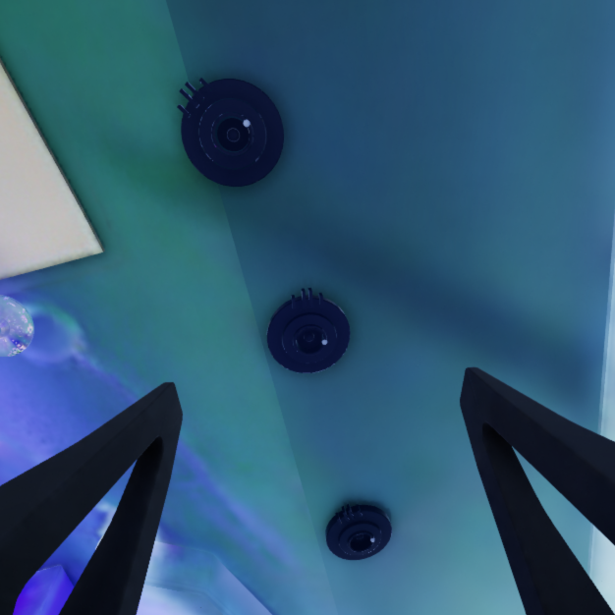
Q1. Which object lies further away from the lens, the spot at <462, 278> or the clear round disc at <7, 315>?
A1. the spot at <462, 278>

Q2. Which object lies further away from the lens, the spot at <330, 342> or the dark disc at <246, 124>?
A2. the spot at <330, 342>

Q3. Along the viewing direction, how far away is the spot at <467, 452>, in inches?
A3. approximately 12in

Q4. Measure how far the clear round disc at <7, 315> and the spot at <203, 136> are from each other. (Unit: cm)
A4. approximately 15cm

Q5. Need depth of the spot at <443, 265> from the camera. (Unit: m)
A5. approximately 0.25m

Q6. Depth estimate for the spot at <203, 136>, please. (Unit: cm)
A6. approximately 20cm

